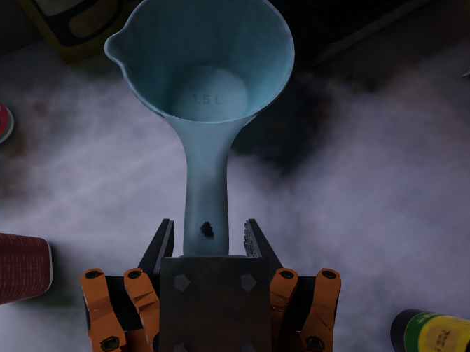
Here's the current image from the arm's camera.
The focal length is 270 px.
<question>I need the offset from my fingertips to the light blue water scoop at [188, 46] along my own left/right, up/down and forward/back axes.</question>
<answer>About 0.025 m to the left, 0.161 m up and 0.207 m forward.</answer>
<question>left/right distance from the fingertips to point [321, 227]</question>
<answer>Looks like 0.133 m to the right.</answer>
<question>Aligning with point [136, 136]. Lateral correction? Vertical correction?</question>
<answer>About 0.092 m to the left and 0.049 m up.</answer>
<question>From the tips of the fingers, how far forward along the approach axis is point [321, 227]?</question>
<answer>Point [321, 227] is 0.108 m ahead.</answer>
